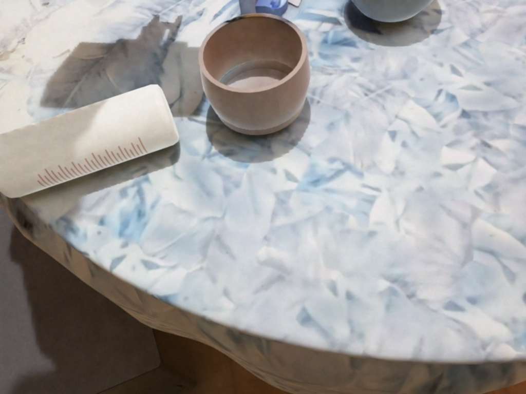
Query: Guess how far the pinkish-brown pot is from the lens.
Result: approximately 49 cm
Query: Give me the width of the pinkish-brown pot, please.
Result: approximately 10 cm
